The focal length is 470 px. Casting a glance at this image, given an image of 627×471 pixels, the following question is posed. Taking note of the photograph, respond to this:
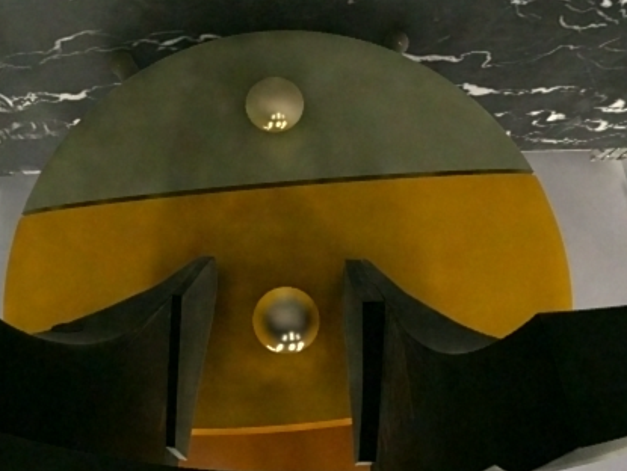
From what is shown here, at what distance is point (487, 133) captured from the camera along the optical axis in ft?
0.60

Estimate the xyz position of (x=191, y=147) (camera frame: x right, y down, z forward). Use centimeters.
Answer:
(-4.6, -3.3, 16.9)

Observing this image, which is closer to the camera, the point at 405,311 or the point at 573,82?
the point at 405,311

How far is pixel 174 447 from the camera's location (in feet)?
0.35

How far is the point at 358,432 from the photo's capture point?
0.371 feet

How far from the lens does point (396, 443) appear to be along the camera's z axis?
0.09 metres

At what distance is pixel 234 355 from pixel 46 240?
0.09 m

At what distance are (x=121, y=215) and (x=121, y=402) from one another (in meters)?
0.10

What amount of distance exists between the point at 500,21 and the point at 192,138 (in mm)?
177

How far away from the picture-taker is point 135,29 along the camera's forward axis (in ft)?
0.65

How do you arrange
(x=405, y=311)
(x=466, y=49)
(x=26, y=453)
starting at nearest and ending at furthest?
(x=26, y=453), (x=405, y=311), (x=466, y=49)

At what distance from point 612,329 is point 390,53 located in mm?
182

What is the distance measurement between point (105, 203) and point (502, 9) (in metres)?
0.21

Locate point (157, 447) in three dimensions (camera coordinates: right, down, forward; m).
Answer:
(-0.036, 0.052, 0.099)

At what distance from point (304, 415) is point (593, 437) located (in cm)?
12.8

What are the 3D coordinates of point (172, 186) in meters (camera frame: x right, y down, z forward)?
(-0.051, -0.017, 0.164)

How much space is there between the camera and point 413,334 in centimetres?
8.3

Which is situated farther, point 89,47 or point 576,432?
point 89,47

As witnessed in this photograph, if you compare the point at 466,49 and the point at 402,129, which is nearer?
the point at 402,129

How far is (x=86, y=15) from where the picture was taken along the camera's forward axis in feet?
0.59

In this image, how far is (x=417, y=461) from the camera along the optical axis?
74 millimetres

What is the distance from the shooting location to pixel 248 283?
0.15 m

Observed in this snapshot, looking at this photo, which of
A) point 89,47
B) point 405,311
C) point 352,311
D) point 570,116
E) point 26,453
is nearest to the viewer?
point 26,453
